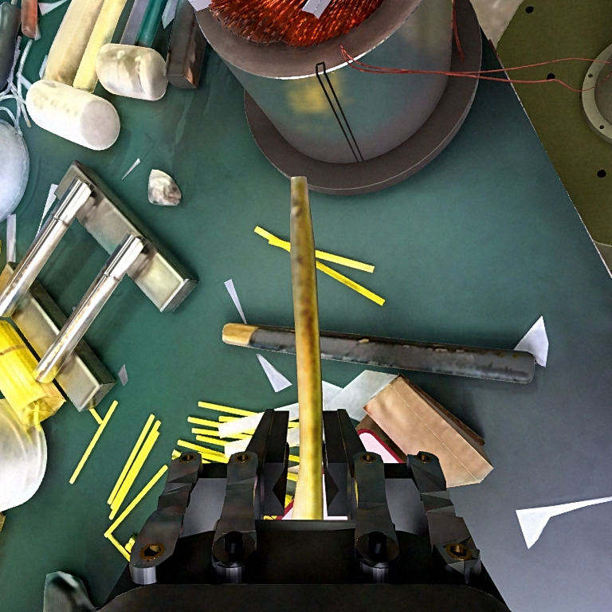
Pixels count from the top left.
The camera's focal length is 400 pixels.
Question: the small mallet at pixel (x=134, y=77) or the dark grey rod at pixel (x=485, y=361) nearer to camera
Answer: dark grey rod

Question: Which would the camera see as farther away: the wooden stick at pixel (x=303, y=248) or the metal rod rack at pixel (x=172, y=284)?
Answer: metal rod rack

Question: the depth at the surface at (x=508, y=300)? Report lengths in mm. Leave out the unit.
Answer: 321

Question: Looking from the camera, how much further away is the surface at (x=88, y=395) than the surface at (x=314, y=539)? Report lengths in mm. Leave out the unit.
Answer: 308

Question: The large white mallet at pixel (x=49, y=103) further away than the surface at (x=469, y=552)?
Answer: Yes

